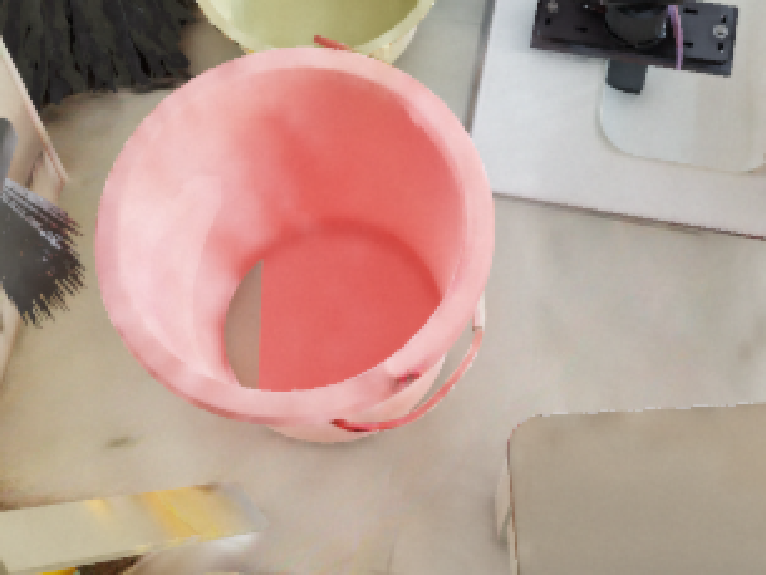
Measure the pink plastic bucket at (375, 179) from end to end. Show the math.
Physical size ≈ 35.2 cm
Opposite edges: (108, 178), (484, 288)
Apparent size = √((484 - 108)² + (288 - 178)²) = 392 px
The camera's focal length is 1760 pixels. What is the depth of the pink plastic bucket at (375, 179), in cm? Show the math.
Distance = focal length · physical size / apparent size = 1760 · 35.2 / 392 = 158.0 cm
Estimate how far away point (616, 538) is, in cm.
144.3
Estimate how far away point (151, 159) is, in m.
1.609
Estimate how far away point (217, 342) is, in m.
1.781
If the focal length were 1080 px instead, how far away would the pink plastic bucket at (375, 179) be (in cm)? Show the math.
Distance = focal length · physical size / apparent size = 1080 · 35.2 / 392 = 97.0 cm
